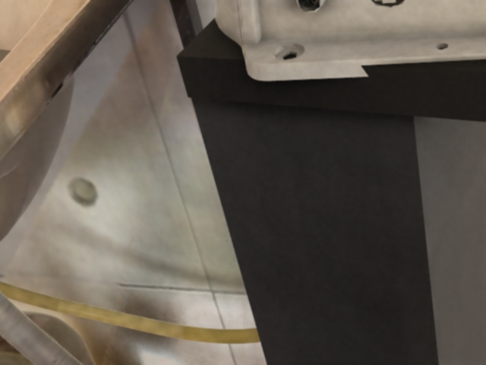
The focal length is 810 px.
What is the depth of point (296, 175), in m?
0.494
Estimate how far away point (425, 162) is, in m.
0.454
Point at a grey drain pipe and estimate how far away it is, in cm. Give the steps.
Pixel: (34, 343)
Opposite edges: (2, 337), (24, 313)
Apparent size = √((24 − 2)² + (337 − 313)²) = 33 px
True size ≈ 3.6 cm
Depth = focal length × true size / apparent size = 810 × 3.6 / 33 = 88.4 cm
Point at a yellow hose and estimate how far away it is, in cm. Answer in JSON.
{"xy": [191, 335], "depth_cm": 97.7}
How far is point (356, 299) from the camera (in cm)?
53.7
